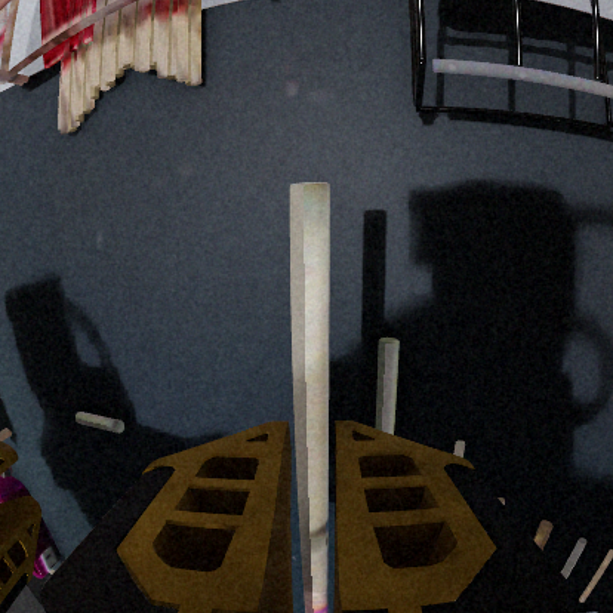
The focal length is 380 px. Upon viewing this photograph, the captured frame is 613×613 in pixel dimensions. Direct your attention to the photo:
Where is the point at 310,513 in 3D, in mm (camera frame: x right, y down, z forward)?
(0, 57, 96)

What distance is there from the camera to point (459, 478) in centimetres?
5.7

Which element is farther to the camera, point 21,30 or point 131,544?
point 21,30

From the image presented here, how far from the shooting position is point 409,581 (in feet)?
0.11

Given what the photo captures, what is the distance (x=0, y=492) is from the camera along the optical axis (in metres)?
0.22

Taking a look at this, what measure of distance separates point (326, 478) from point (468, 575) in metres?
0.06

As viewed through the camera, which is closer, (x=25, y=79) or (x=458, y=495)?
(x=458, y=495)

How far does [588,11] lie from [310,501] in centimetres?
20.0

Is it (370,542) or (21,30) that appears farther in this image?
(21,30)

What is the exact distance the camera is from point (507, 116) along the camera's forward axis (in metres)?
0.11

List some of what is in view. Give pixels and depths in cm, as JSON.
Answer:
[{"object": "long wooden stick", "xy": [311, 492], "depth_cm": 9.4}, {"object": "loose wooden stick", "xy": [385, 360], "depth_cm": 13.2}]

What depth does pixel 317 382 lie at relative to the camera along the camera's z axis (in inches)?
3.41

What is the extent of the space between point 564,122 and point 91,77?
19.5 centimetres

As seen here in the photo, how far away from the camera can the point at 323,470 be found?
93 millimetres

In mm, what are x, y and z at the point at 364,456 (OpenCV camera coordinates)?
(11, 29, 70)

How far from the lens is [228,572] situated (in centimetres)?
3.7

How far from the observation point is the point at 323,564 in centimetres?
10.2
